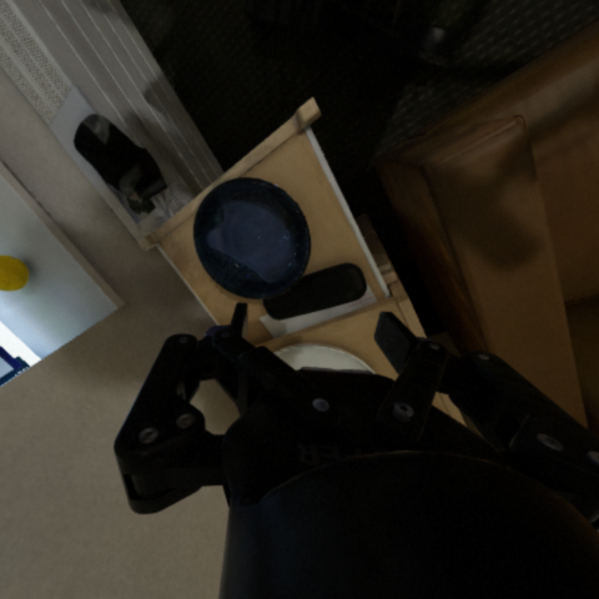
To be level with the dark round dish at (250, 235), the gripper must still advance 27.3 cm.
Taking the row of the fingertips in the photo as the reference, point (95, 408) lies below it.
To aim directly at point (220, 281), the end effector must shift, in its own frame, down.
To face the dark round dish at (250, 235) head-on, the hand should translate 6.5 cm left and 1.0 cm up.
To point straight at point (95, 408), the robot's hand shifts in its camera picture down.
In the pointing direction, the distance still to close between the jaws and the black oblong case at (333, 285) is 22.2 cm.
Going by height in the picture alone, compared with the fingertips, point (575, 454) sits lower.
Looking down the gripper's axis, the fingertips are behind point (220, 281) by 23.9 cm.
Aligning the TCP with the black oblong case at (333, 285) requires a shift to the right.
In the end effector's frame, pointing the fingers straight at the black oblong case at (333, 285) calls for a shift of 7.4 cm right and 6.0 cm down.
